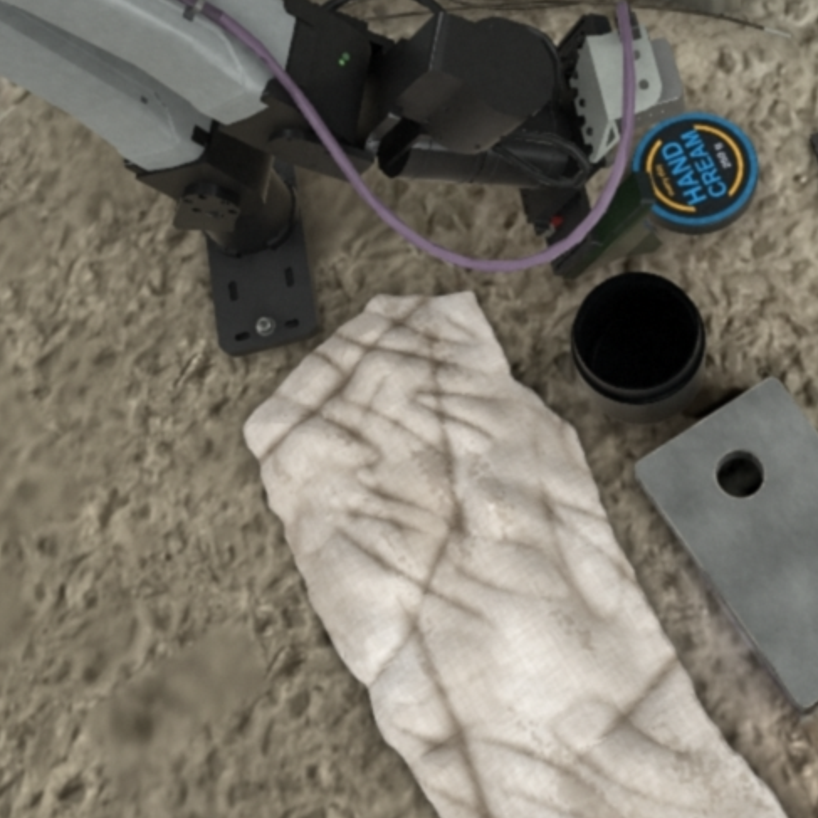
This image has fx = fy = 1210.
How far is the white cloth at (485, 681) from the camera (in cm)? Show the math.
Actual size ≈ 17.4 cm
Edges: (386, 741), (641, 589)
Size in pixels = √((641 - 386)² + (741 - 589)²) = 297 px
Distance = focal length × actual size / size in pixels = 1210 × 17.4 / 297 = 70.9 cm
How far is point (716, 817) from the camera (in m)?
0.684
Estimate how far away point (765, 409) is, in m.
0.766
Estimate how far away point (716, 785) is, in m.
0.692
